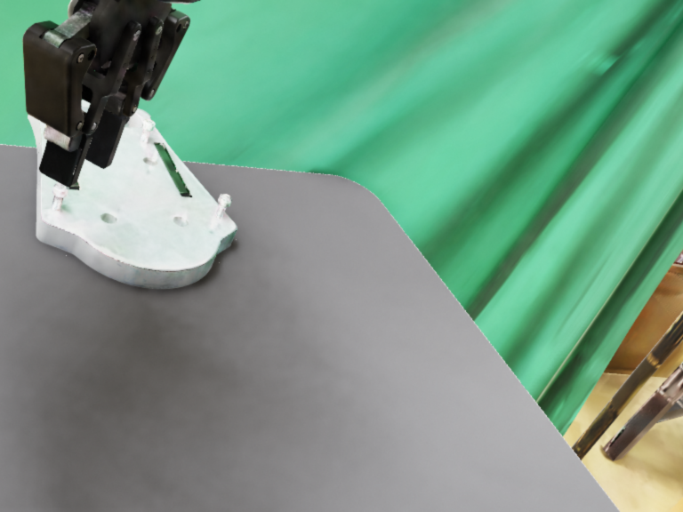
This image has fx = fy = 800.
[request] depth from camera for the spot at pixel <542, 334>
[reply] The range from the camera to the spot at pixel <542, 334> is 41.2 inches.
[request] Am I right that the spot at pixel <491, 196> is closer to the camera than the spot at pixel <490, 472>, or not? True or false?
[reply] False.
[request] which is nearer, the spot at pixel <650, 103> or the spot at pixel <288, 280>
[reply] Between the spot at pixel <650, 103> and the spot at pixel <288, 280>, the one more in the foreground is the spot at pixel <288, 280>.
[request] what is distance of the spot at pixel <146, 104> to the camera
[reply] The z-distance from the camera to the spot at pixel <146, 104> is 36.9 inches.
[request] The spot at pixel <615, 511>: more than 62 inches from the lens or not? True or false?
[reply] False.
